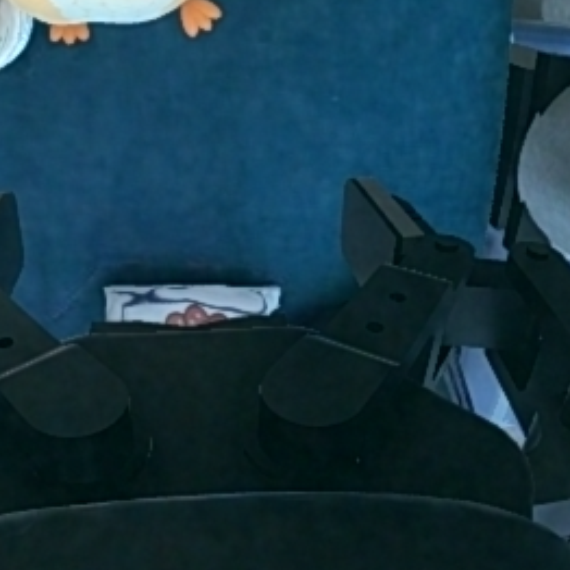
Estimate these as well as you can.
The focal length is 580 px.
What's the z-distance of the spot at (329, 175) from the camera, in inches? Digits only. 17
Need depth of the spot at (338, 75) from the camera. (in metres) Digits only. 0.39
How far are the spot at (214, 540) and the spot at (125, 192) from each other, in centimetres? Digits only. 40
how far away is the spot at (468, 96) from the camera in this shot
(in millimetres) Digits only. 422
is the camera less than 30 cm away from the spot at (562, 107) no
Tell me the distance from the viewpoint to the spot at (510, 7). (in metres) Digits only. 0.39
